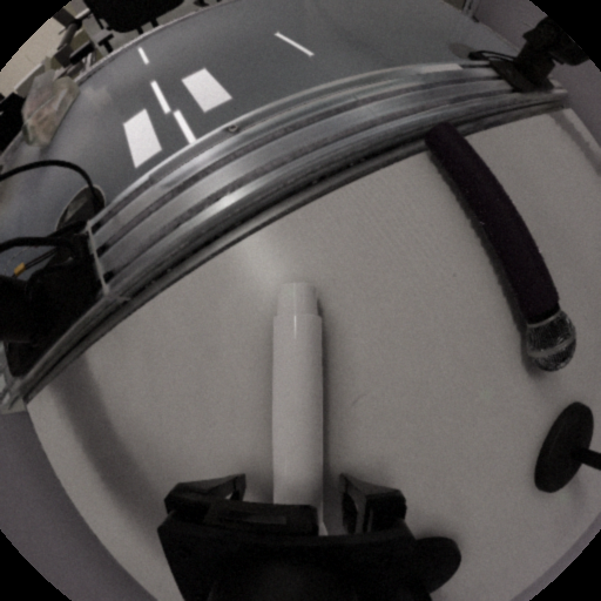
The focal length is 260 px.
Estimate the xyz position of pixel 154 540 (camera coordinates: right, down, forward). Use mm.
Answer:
(-156, 256, 160)

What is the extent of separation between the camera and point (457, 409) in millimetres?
171

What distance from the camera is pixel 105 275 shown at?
184 millimetres

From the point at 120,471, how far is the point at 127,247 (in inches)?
8.49

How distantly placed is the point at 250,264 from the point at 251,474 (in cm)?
16.6

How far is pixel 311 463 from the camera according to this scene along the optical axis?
0.457 ft

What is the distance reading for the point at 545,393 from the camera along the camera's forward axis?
0.166 m

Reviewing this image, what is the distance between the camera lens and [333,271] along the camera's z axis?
0.190 meters

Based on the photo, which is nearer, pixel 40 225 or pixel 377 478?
pixel 377 478

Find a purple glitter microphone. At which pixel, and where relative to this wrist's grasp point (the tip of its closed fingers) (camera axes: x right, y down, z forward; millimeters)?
[528,265], offset (182, -161, -14)

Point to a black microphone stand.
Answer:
[560,432]

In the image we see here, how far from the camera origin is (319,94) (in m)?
0.199

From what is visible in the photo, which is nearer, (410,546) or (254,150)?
(410,546)

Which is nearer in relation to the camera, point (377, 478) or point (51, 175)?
point (377, 478)

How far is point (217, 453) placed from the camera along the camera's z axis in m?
0.174

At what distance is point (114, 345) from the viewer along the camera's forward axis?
189mm

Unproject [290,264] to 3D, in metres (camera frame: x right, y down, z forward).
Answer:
(-0.007, -0.027, 0.192)

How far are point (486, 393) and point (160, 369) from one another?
27.2 cm

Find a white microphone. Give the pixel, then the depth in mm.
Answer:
(289, 464), 138 mm

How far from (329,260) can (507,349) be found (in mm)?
177
